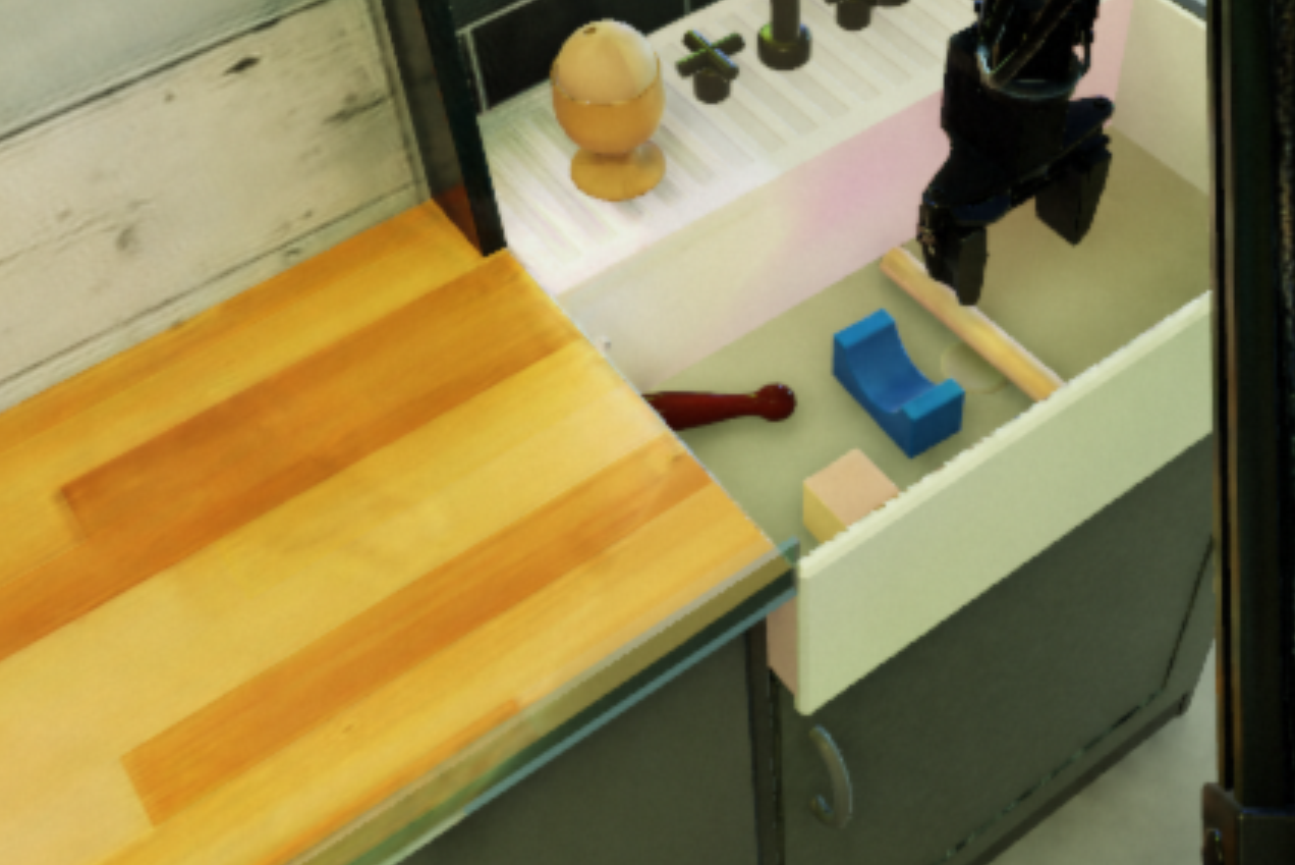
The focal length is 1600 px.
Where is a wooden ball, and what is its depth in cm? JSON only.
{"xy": [587, 59], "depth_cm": 64.7}
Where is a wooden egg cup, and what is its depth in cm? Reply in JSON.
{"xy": [606, 129], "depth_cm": 65.9}
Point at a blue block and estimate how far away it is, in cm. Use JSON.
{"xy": [914, 429], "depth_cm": 69.0}
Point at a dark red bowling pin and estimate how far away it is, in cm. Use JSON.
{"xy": [691, 411], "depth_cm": 71.3}
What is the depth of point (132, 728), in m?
0.537
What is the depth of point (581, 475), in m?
0.599
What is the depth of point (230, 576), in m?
0.576
